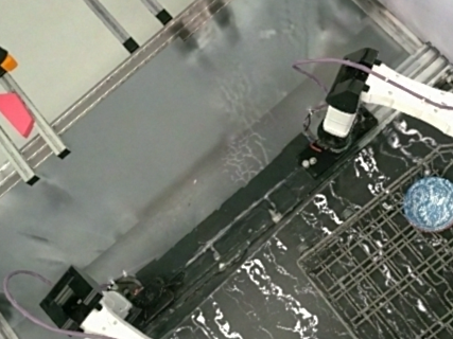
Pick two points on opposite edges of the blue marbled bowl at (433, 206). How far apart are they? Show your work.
Physical size ≈ 11.6 cm
Opposite edges: (432, 176), (432, 230)
Size in the image = 230 - 176 = 54 px
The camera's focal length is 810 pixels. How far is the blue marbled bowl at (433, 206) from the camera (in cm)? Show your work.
Depth = focal length · physical size / size in the image = 810 · 11.6 / 54 = 174.0 cm
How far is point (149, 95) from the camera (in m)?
2.019
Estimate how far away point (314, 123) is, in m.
1.914
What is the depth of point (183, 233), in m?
1.890
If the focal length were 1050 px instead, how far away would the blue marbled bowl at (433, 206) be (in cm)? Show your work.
Depth = focal length · physical size / size in the image = 1050 · 11.6 / 54 = 225.6 cm
